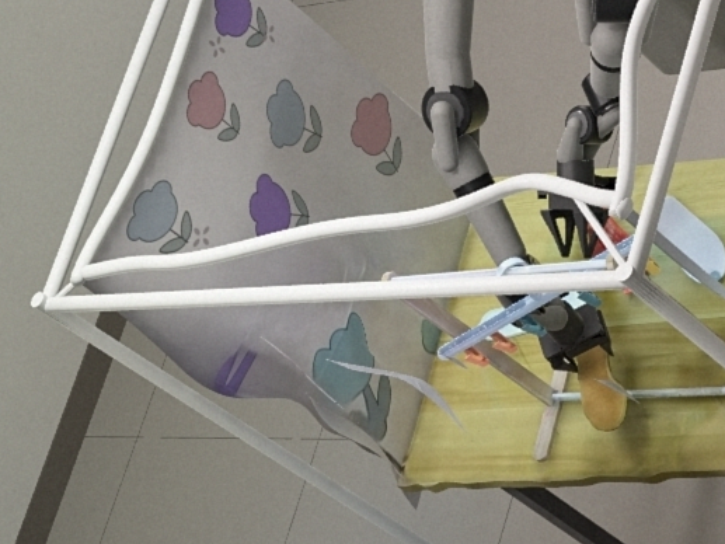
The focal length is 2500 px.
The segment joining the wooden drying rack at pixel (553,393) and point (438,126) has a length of 0.55 metres.
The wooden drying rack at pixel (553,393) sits 4.08 metres from the camera.
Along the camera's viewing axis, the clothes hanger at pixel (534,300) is 3.71 metres out.
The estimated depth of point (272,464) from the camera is 5.60 metres.
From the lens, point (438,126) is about 3.78 metres away.
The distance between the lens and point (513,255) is 3.81 metres.
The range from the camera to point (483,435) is 4.16 metres.
